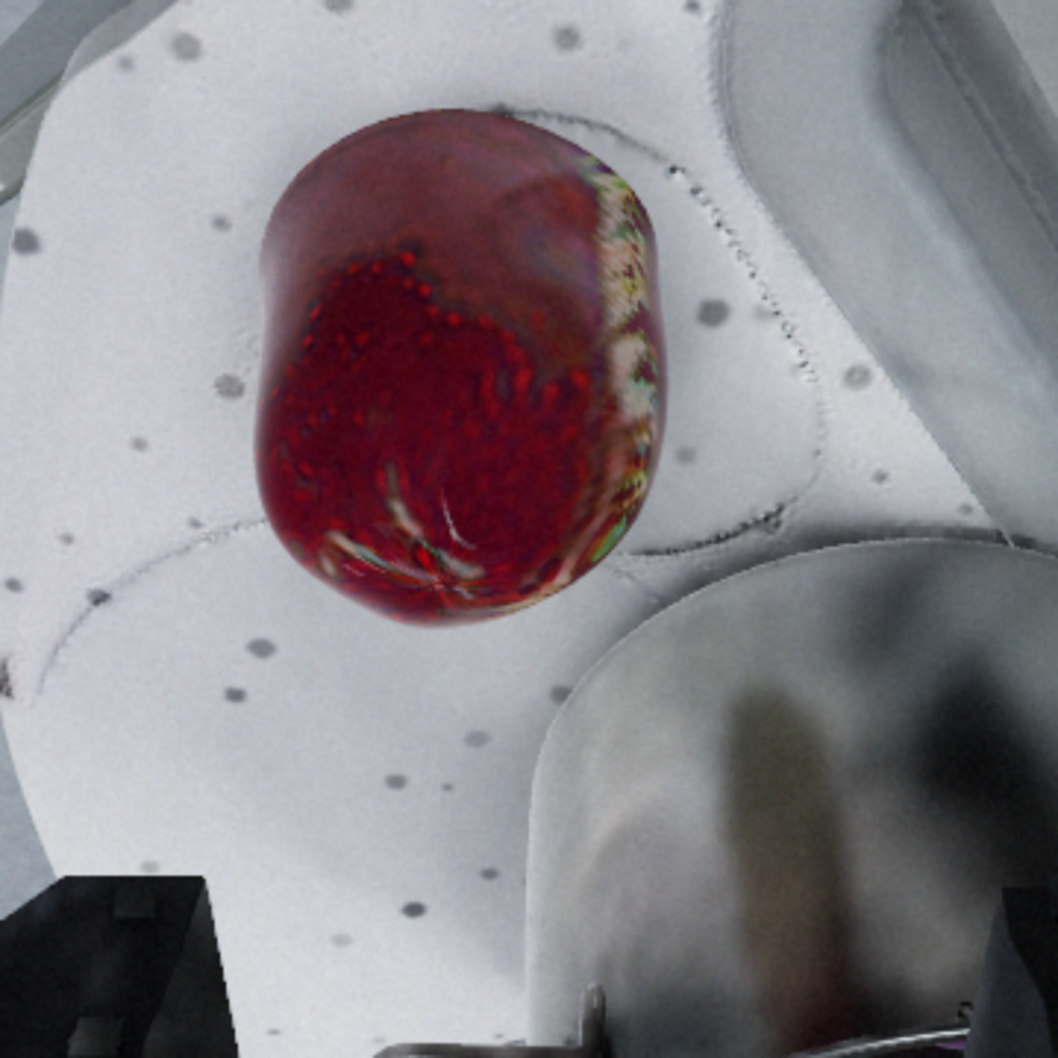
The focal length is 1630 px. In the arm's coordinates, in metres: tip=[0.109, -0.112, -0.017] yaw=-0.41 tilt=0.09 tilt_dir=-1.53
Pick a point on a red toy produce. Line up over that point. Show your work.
Red toy produce: pixel (436, 351)
Where the gripper would land: (564, 571)
Offset right in the image ≈ -0.010 m
Offset up in the image ≈ 0.016 m
Image right, in the arm's axes = (cos(yaw), sin(yaw)) = (cos(-0.41), sin(-0.41)) = (0.917, -0.399)
Image up, in the arm's axes = (-sin(yaw), cos(yaw)) = (0.399, 0.917)
Move = offset right × image right + offset up × image up = -0.010 × (0.917, -0.399) + 0.016 × (0.399, 0.917) = (-0.003, 0.019) m
Goal = tip + move = (0.109, -0.112) + (-0.003, 0.019) = (0.106, -0.093) m
Distance to move = √((-0.003)² + 0.019²) = 0.019 m
Lined up to begin with (within 0.02 m)? 0.019 < 0.02, so yes
